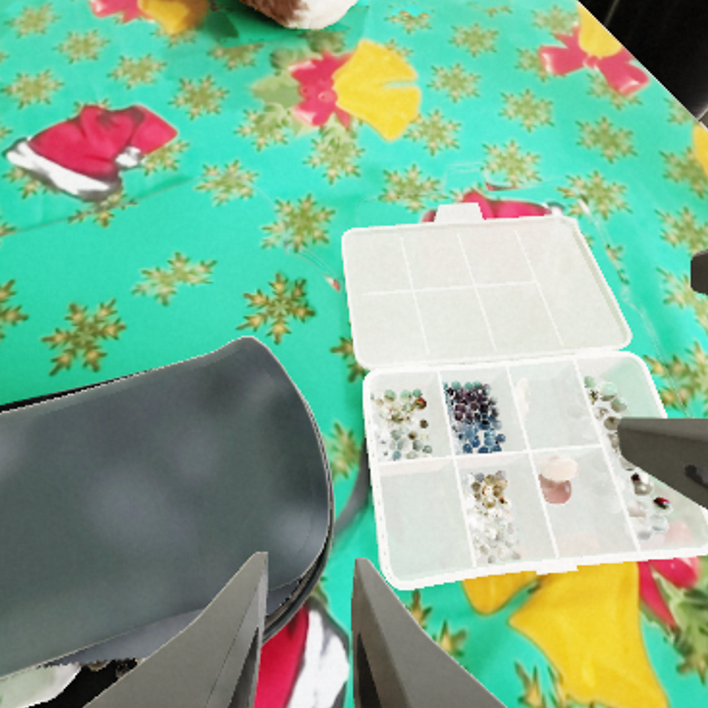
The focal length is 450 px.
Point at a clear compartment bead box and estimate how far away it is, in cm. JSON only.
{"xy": [427, 299], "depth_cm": 24.2}
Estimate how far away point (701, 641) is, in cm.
19.1
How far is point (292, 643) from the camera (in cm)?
18.7
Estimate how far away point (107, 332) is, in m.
0.251
